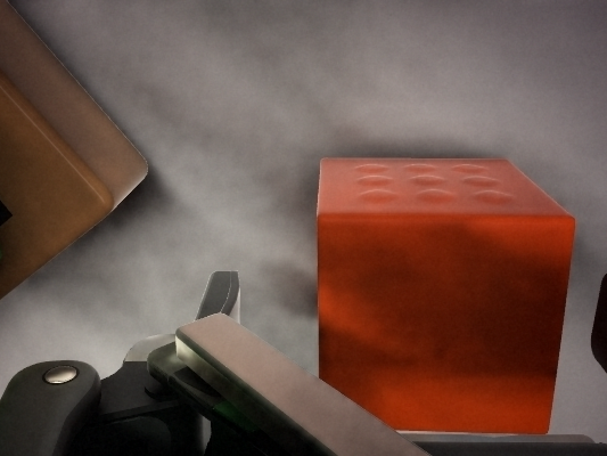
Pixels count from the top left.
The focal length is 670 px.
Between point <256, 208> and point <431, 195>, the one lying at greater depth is point <256, 208>.
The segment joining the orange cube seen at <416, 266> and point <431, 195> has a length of 2 centimetres.
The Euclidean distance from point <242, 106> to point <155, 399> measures 10 centimetres.
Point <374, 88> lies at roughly 19 centimetres from the camera.
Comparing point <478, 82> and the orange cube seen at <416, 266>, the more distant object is point <478, 82>.
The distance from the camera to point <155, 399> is 11 centimetres.
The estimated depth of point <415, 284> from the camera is 14 centimetres.
